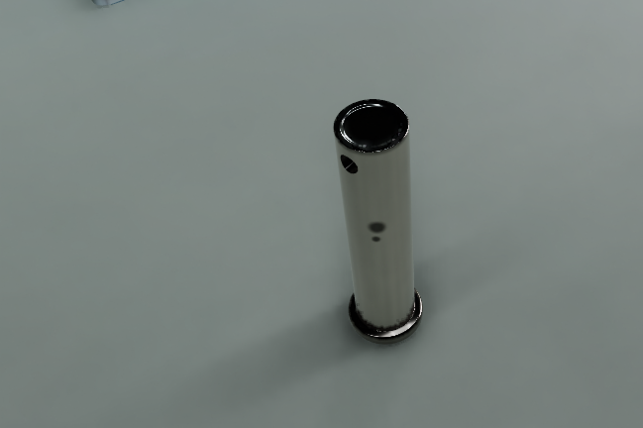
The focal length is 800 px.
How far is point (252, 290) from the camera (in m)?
0.198
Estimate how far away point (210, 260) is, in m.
0.205
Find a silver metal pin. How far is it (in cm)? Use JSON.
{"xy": [377, 260], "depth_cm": 16.4}
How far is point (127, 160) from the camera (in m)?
0.231
